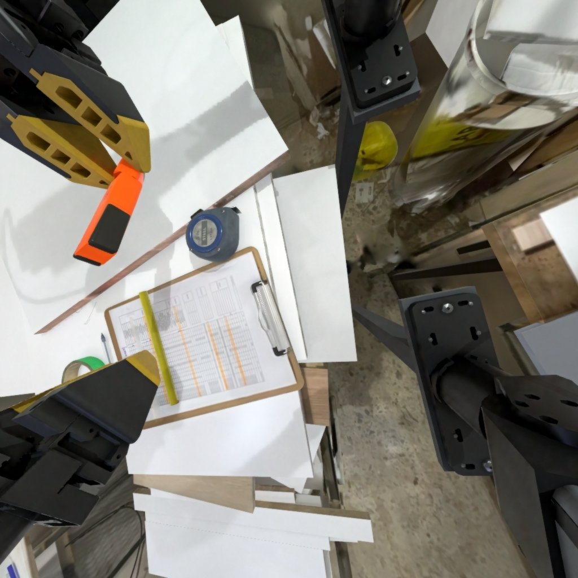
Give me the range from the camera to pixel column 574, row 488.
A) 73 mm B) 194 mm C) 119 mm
A) 73 mm
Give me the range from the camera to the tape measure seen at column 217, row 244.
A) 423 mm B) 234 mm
B) 234 mm
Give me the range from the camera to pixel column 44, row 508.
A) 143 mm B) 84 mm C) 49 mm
B) 84 mm
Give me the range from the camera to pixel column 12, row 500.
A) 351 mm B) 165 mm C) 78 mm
C) 78 mm
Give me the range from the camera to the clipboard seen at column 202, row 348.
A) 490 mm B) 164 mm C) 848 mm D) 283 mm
D) 283 mm
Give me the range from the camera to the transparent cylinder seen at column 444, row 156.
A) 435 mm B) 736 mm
B) 736 mm
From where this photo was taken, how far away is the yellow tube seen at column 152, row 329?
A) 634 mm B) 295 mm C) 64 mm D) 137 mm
B) 295 mm
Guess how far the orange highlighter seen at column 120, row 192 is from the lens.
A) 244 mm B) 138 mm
B) 138 mm
